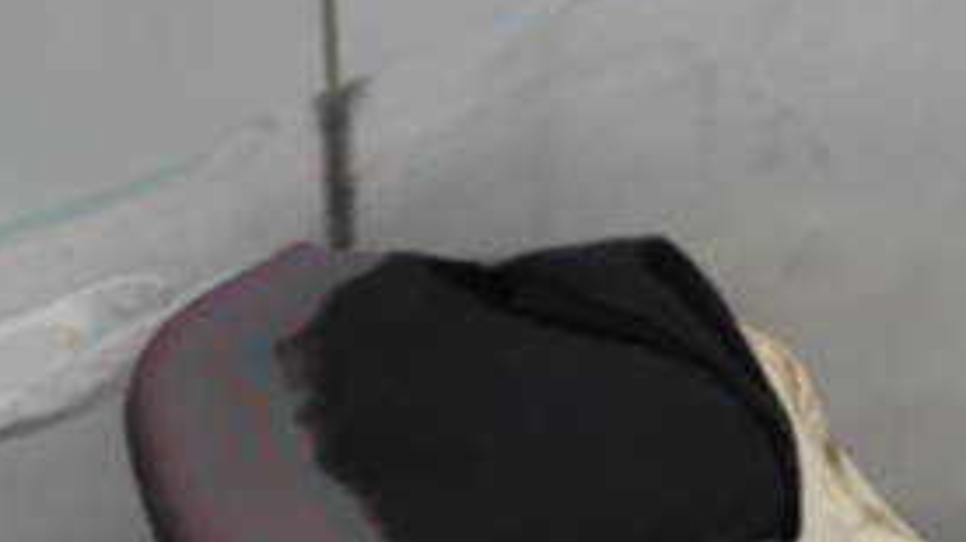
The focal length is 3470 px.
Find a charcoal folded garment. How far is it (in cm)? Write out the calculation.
Pixel: (638, 400)
Edge pixels: (140, 492), (759, 362)
Apparent size = √((759 − 140)² + (492 − 362)²) = 633 px
Physical size ≈ 23.0 cm
Distance = focal length × physical size ÷ apparent size = 3470 × 23.0 ÷ 633 = 126.1 cm
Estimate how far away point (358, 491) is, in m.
1.18
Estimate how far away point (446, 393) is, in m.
1.21
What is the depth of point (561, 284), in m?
1.25
